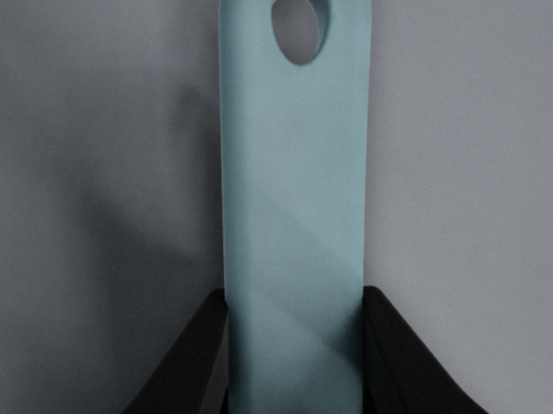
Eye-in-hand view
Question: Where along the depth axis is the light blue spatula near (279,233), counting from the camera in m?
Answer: 0.099

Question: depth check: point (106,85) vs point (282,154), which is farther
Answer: point (106,85)

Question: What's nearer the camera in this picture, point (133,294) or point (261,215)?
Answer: point (261,215)

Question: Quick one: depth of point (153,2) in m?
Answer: 0.130

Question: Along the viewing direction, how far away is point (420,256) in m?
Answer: 0.126

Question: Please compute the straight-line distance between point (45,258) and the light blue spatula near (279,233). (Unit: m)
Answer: 0.050

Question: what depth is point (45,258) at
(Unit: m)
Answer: 0.126

